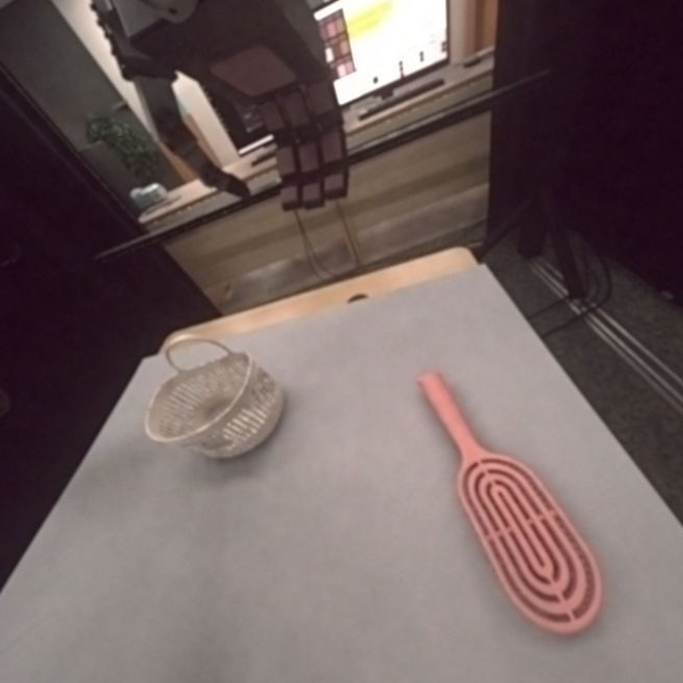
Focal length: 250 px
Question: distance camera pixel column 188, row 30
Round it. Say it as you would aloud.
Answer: Seventeen centimetres.

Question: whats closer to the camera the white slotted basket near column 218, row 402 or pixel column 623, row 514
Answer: Pixel column 623, row 514.

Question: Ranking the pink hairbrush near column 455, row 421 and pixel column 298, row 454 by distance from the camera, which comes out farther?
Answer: Pixel column 298, row 454.

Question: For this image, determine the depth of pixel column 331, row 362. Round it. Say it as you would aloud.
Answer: Forty-three centimetres.

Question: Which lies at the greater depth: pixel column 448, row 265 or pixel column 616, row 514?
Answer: Pixel column 448, row 265.

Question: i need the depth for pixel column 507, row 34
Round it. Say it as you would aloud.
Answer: Seventy-three centimetres.

